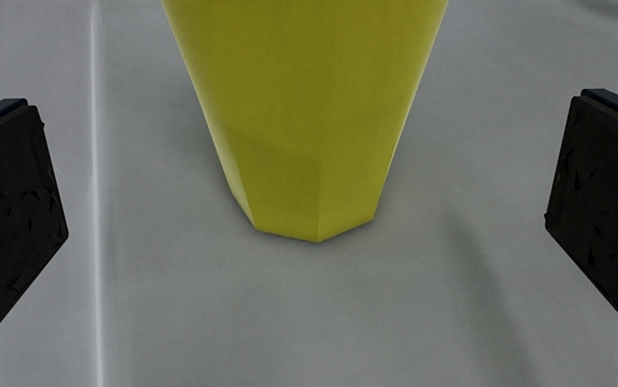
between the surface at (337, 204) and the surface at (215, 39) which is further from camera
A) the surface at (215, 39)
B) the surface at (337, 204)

B)

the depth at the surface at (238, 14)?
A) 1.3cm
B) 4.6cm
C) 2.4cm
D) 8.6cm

D)

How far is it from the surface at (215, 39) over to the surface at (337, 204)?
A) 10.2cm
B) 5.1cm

B)

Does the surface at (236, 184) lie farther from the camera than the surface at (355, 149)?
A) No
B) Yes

B)

